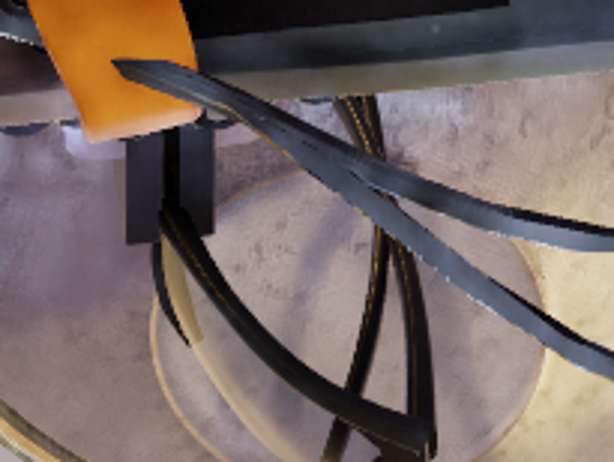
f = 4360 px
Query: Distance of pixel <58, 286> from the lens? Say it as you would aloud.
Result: ninety centimetres
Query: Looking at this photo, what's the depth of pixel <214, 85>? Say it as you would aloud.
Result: sixty-six centimetres
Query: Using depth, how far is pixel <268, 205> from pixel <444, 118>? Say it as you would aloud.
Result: four centimetres
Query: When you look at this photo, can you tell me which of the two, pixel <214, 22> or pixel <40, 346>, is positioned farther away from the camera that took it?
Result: pixel <40, 346>
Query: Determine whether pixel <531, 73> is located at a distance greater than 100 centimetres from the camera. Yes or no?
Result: no
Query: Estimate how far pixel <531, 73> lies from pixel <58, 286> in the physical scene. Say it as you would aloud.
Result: twenty-four centimetres
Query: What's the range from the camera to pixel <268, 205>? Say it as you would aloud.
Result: ninety-three centimetres
